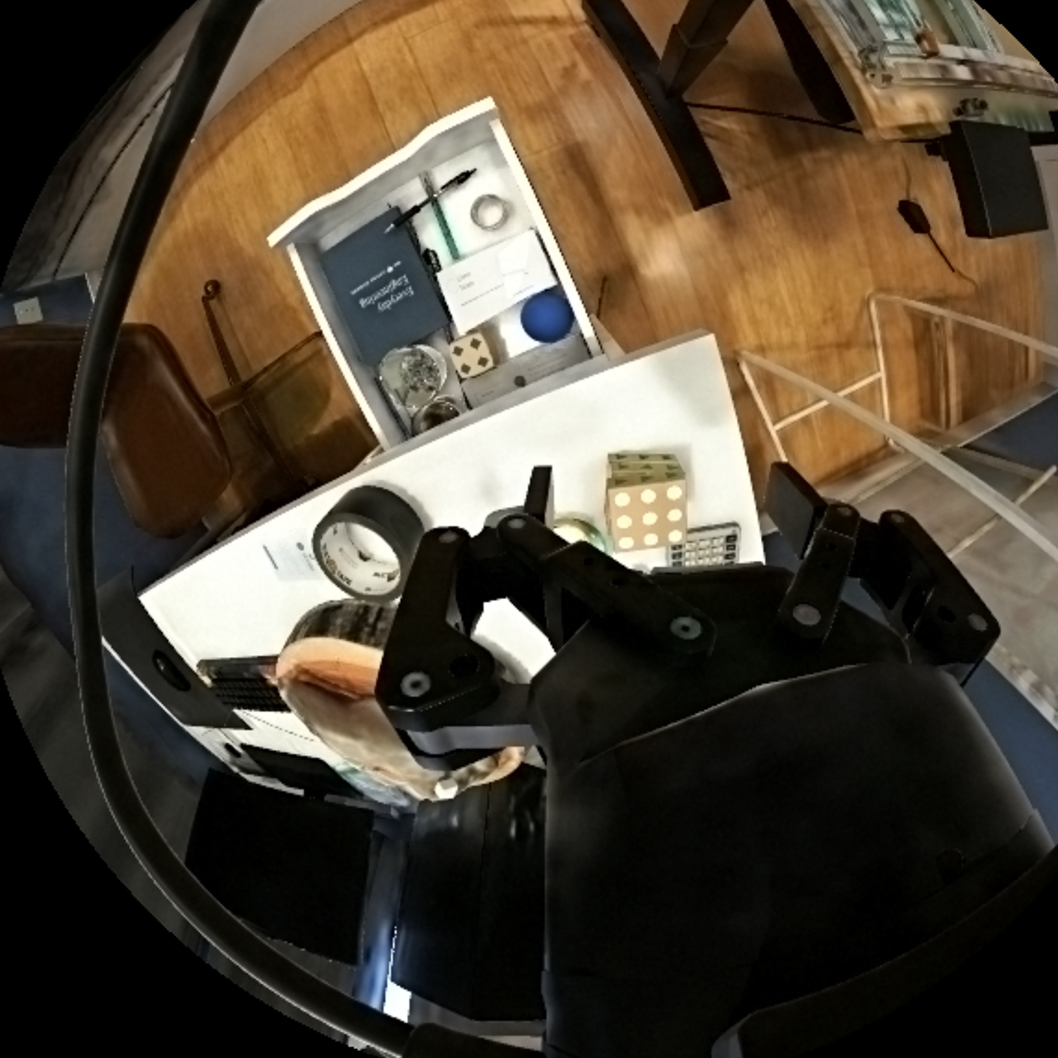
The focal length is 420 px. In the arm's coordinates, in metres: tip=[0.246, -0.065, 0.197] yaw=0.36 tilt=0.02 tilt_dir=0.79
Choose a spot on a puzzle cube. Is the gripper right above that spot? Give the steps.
Puzzle cube: at (640, 525)
Going straight down, the gripper lands at: (619, 380)
Error right in the image ≈ 0.011 m
Error up in the image ≈ -0.093 m
Image right, in the arm's axes = (cos(yaw), sin(yaw)) = (cos(0.36), sin(0.36)) = (0.936, 0.352)
Image up, in the arm's axes = (-sin(yaw), cos(yaw)) = (-0.352, 0.936)
Move = error right · image right + error up · image up = 0.011 · (0.936, 0.352) + (-0.093) · (-0.352, 0.936) = (0.043, -0.083) m
Goal = tip + move = (0.246, -0.065) + (0.043, -0.083) = (0.289, -0.148) m
Length of the move = √(0.043² + (-0.083)²) = 0.093 m
Lined up (within 0.02 m)? 0.093 ≥ 0.02, so no
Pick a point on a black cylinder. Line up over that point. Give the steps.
Black cylinder: at (382, 510)
Going straight down, the gripper lands at: (619, 380)
Error right in the image ≈ -0.197 m
Error up in the image ≈ -0.092 m
Image right, in the arm's axes = (cos(yaw), sin(yaw)) = (cos(0.36), sin(0.36)) = (0.936, 0.352)
Image up, in the arm's axes = (-sin(yaw), cos(yaw)) = (-0.352, 0.936)
Move = error right · image right + error up · image up = -0.197 · (0.936, 0.352) + (-0.092) · (-0.352, 0.936) = (-0.152, -0.155) m
Goal = tip + move = (0.246, -0.065) + (-0.152, -0.155) = (0.094, -0.220) m
Length of the move = √((-0.152)² + (-0.155)²) = 0.217 m
Lined up before the move (within 0.02 m)? 0.217 ≥ 0.02, so no
